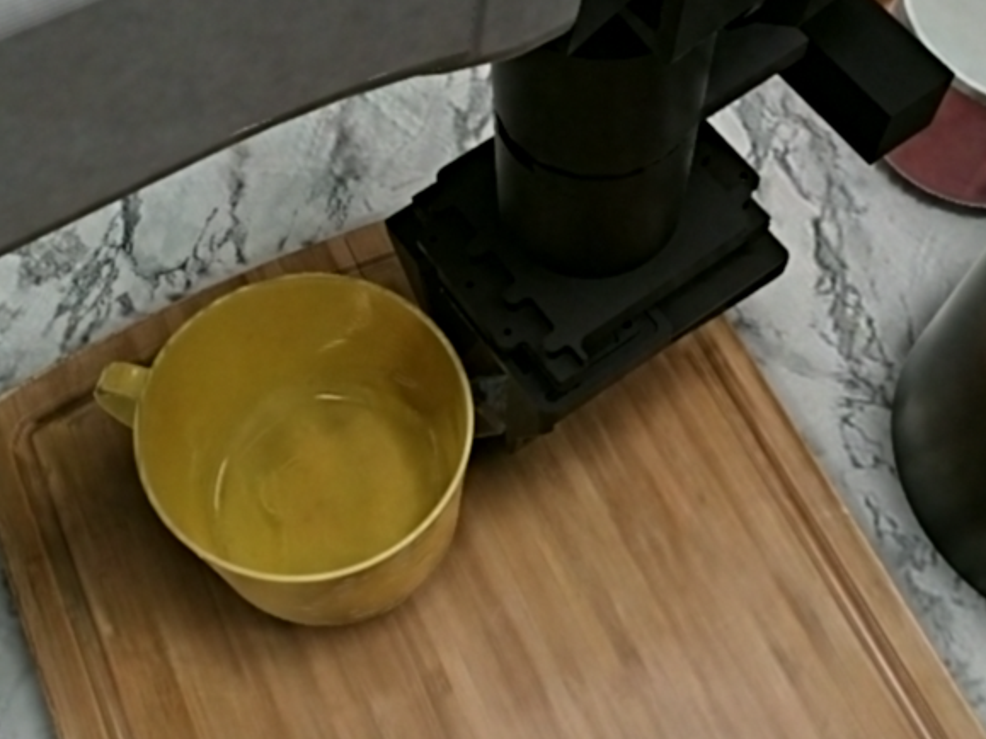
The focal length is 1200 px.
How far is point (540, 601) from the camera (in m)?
0.44
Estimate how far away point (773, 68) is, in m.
0.36
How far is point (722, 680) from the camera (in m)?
0.43
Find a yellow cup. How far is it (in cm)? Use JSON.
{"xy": [363, 467], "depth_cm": 46.1}
